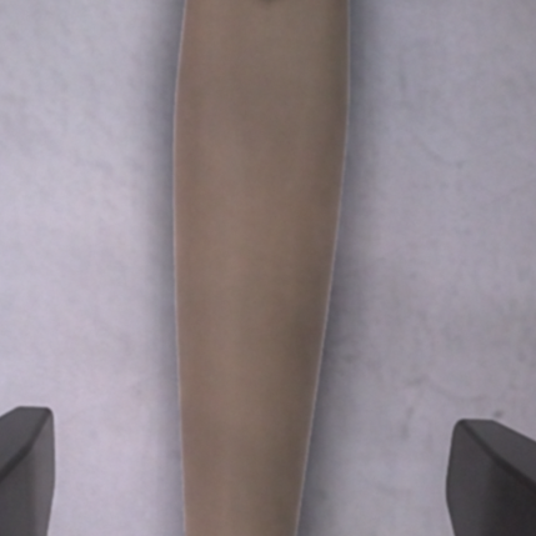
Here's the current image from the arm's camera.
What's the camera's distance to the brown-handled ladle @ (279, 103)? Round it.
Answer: 12 centimeters
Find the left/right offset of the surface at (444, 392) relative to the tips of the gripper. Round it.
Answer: 3 centimeters to the right
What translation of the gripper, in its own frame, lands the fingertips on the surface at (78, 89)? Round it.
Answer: 2 centimeters to the left / 4 centimeters up / 5 centimeters forward
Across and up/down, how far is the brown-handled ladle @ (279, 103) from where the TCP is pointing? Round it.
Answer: 0 centimeters to the right / 4 centimeters up
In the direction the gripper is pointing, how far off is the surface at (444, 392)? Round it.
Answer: 4 centimeters
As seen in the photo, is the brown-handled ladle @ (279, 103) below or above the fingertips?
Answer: above
